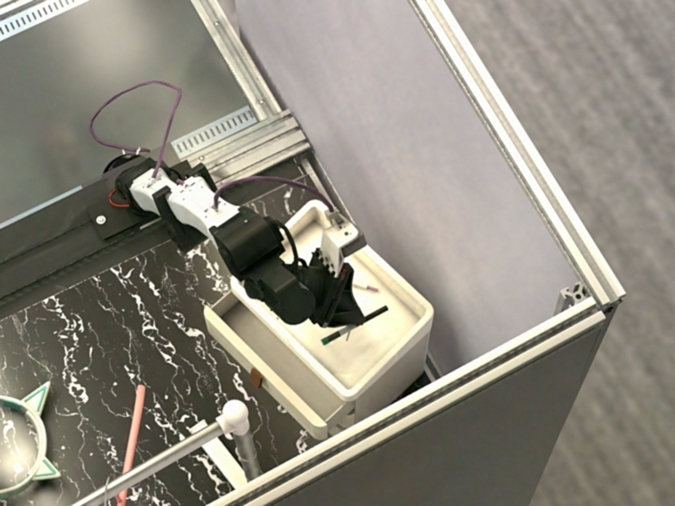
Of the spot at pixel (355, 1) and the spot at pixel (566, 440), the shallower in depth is the spot at pixel (355, 1).
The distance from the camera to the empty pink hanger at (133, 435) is 2.11 m.
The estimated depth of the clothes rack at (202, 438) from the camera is 2.00 m.
